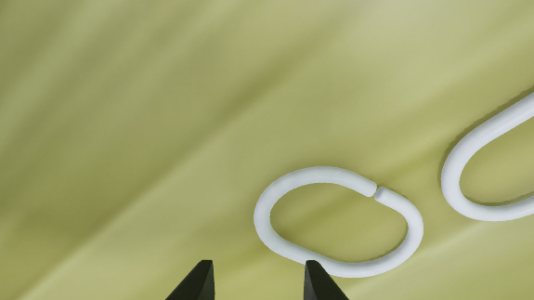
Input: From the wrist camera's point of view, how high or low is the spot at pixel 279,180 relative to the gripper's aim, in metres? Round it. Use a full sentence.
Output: In the wrist view, the vertical jog that puts the tool tip in line with the spot at pixel 279,180 is 0.02 m up.
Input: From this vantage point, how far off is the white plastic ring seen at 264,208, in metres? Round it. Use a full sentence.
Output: The distance between the lens and the white plastic ring seen at 264,208 is 0.13 m.
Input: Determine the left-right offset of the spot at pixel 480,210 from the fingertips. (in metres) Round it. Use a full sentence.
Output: The arm's lateral step to align the jaws with the spot at pixel 480,210 is 0.07 m right.
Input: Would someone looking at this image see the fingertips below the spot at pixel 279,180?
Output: Yes.
